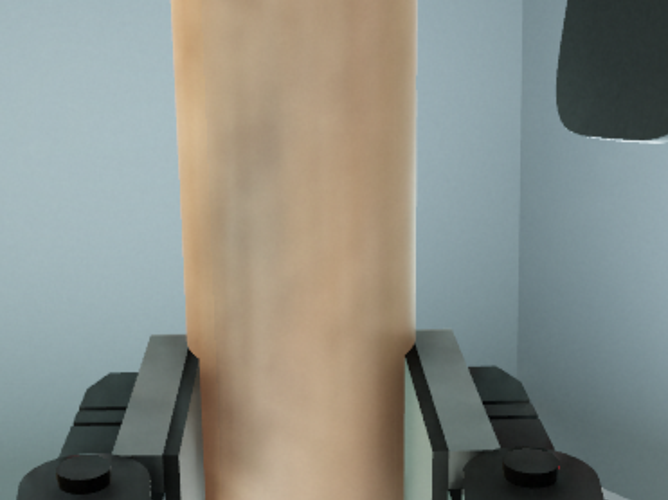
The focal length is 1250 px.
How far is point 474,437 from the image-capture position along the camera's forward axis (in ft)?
0.409

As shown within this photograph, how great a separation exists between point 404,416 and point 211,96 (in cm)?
4.4

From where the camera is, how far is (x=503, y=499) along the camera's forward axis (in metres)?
0.111

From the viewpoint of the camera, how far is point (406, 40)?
0.445 feet

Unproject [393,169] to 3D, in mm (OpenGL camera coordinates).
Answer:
(6, 9, -137)

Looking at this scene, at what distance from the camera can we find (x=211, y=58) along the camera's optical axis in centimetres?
13.2

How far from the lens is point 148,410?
13.1 centimetres

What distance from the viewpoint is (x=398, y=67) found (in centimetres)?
13.5

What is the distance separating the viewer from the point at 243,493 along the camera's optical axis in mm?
145

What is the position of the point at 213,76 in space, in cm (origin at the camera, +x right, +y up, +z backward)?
(-1.3, 1.8, -13.2)

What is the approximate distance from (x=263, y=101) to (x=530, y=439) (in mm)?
45

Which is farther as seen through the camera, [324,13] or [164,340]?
[164,340]

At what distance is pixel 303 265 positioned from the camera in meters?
0.135

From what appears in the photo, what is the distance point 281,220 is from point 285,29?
0.020 m

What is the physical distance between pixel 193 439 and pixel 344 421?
0.017 m

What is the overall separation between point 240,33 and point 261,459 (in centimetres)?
4.8

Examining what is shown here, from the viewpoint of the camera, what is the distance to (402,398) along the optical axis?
0.482 feet

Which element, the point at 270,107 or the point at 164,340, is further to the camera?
the point at 164,340

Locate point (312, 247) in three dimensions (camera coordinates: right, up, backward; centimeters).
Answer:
(-0.2, 0.0, -13.5)

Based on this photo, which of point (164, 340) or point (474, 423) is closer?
point (474, 423)
